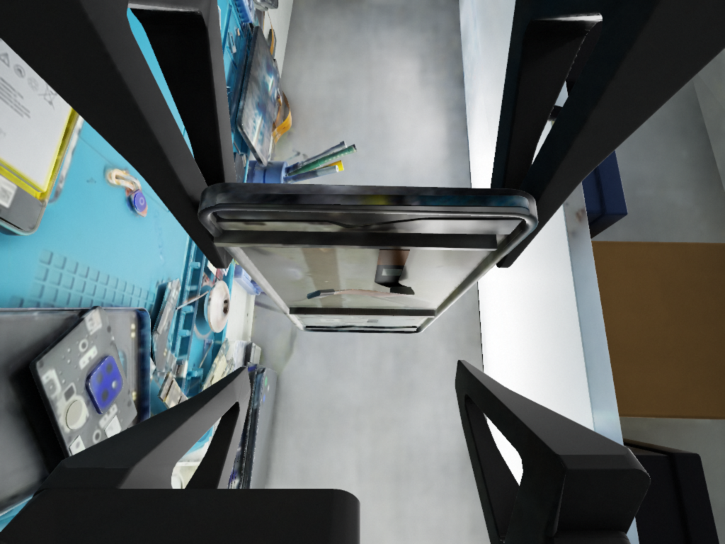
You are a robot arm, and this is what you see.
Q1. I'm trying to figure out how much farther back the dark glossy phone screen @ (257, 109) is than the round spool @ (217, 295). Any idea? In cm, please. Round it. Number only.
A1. 10

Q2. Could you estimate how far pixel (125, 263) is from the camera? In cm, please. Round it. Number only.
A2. 24

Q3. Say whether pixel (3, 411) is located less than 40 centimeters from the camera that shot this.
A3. Yep.

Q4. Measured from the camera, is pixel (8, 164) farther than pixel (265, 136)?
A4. Nope.

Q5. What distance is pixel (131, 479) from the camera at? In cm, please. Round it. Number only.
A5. 8

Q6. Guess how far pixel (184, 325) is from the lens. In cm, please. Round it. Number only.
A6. 31

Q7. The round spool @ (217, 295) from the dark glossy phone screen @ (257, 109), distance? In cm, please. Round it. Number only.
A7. 23

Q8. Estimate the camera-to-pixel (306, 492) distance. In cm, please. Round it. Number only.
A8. 8

